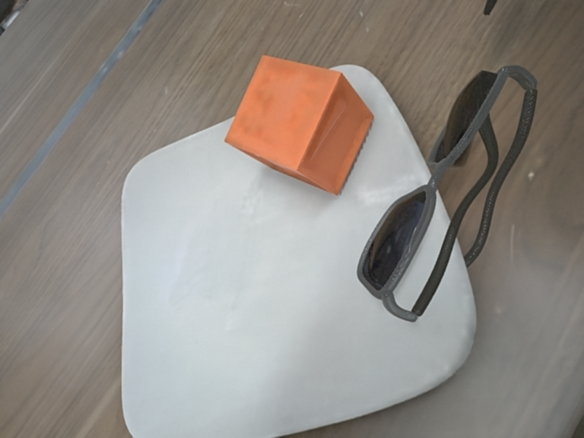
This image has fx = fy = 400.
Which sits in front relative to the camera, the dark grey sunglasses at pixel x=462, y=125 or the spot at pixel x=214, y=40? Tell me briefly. The dark grey sunglasses at pixel x=462, y=125.
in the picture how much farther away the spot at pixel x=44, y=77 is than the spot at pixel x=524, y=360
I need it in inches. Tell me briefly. That's about 10.8 in.
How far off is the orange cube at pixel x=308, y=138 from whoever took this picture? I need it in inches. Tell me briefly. About 7.8 in.
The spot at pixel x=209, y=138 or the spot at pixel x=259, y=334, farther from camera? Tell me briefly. That would be the spot at pixel x=209, y=138.
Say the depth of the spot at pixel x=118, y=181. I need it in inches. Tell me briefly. Looks like 13.5 in.
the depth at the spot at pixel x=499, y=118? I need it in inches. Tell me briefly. That's 9.1 in.
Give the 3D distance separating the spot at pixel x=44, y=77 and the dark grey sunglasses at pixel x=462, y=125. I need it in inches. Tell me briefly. approx 18.4 in
